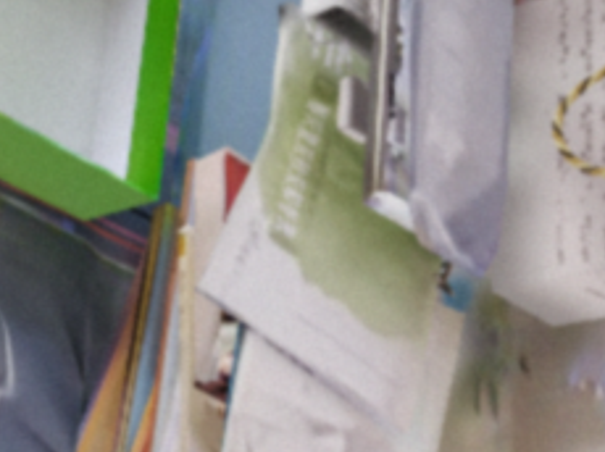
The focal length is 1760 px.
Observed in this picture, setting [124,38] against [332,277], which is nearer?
[332,277]

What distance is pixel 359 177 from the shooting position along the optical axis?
1240 millimetres

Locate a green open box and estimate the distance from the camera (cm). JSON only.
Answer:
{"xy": [46, 1], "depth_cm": 130.2}

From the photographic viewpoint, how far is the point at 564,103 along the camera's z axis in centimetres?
122.7

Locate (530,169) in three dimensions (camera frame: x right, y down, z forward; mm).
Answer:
(161, -40, 1256)

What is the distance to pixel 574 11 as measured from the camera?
4.208 feet

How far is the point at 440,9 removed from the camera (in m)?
1.203

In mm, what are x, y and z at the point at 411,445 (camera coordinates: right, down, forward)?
(74, 148, 1198)

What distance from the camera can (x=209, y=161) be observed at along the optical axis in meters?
1.252

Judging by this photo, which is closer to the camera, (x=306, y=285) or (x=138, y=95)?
(x=306, y=285)

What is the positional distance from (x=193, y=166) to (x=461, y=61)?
0.210 meters

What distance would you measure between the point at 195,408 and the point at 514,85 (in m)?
0.339

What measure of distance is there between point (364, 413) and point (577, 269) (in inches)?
6.86

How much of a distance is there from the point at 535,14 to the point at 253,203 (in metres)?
0.284

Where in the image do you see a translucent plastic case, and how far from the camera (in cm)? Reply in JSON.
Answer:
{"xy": [459, 27], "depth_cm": 121.0}

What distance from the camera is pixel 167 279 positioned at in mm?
1268

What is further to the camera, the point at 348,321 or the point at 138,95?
the point at 138,95

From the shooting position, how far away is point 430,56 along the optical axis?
1.188 metres

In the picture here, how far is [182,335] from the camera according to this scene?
1197 mm
